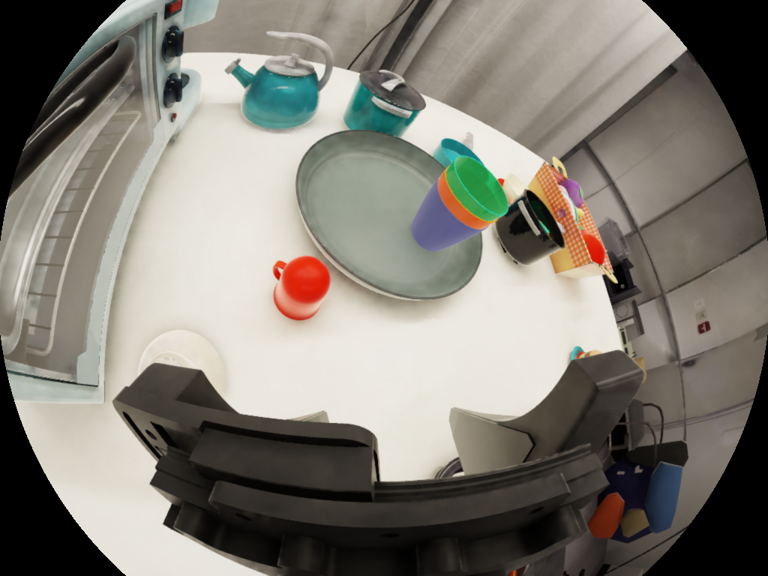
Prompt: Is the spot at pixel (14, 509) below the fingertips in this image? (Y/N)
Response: Y

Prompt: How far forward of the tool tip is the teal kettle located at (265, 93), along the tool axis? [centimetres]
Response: 22 centimetres

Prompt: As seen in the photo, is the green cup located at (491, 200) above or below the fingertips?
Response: above

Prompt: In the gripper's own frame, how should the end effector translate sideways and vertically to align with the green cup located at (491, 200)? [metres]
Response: right 0.12 metres; up 0.11 metres

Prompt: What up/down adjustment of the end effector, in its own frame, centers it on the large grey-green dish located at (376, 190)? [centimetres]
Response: up 12 centimetres

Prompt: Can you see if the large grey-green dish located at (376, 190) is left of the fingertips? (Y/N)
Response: Y

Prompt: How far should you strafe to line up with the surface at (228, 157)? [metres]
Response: left 0.19 metres

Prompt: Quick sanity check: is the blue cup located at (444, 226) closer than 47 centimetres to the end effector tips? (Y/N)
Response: Y

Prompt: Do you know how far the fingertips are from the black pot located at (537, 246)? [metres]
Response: 0.35 metres

